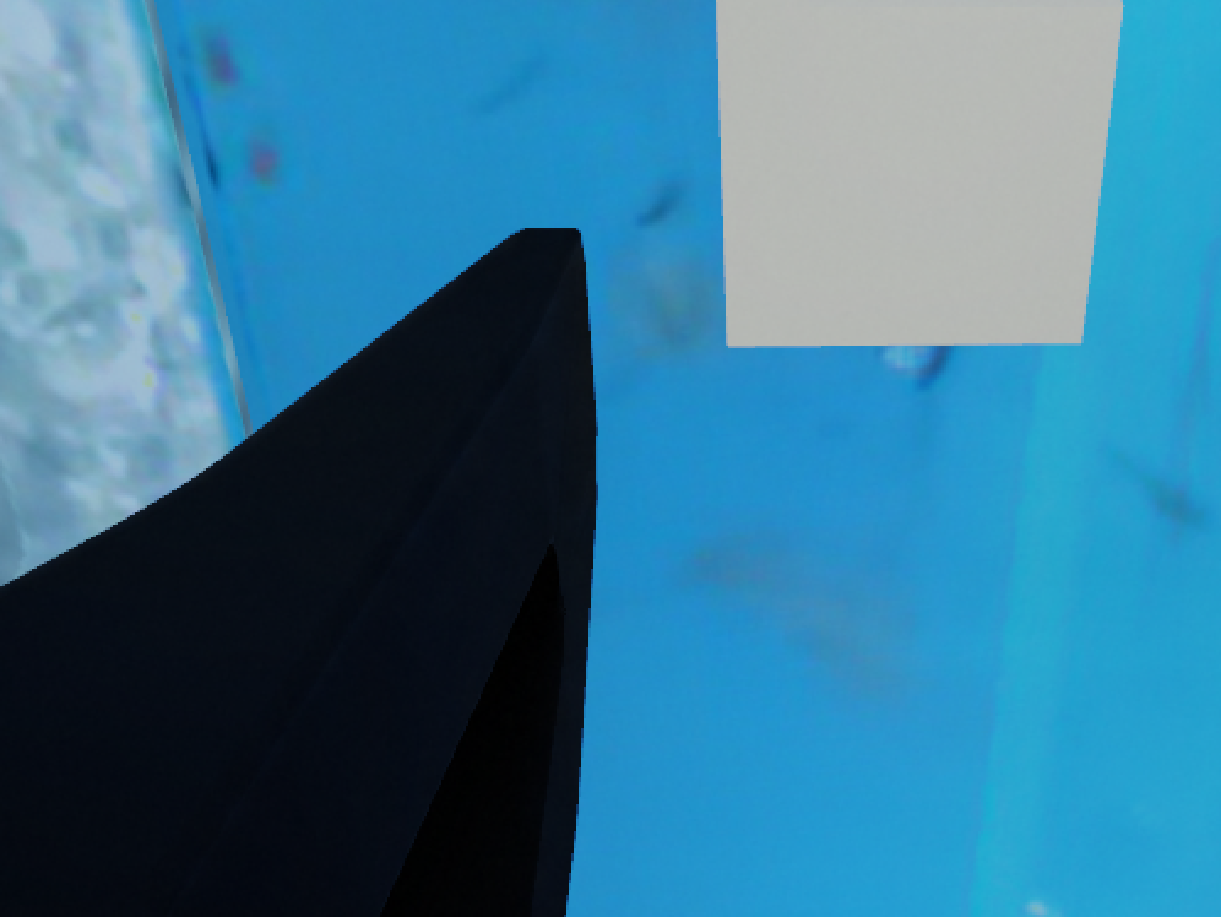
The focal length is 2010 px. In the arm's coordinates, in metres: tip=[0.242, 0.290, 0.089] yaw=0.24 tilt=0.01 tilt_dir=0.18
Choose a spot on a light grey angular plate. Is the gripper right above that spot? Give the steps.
Light grey angular plate: at (866, 167)
Where the gripper would land: (984, 221)
Error right in the picture: about -0.005 m
Error up in the picture: about 0.003 m
Picture right, in the arm's axes = (cos(yaw), sin(yaw)) = (cos(0.24), sin(0.24)) = (0.971, 0.238)
Picture up, in the arm's axes = (-sin(yaw), cos(yaw)) = (-0.238, 0.971)
Move = error right * picture right + error up * picture up = -0.005 * (0.971, 0.238) + 0.003 * (-0.238, 0.971) = (-0.006, 0.002) m
Target = tip + move = (0.242, 0.290) + (-0.006, 0.002) = (0.236, 0.292) m
Length of the move = sqrt((-0.006)^2 + 0.002^2) = 0.006 m
Lined up (within 0.02 m)? 0.006 < 0.02, so yes
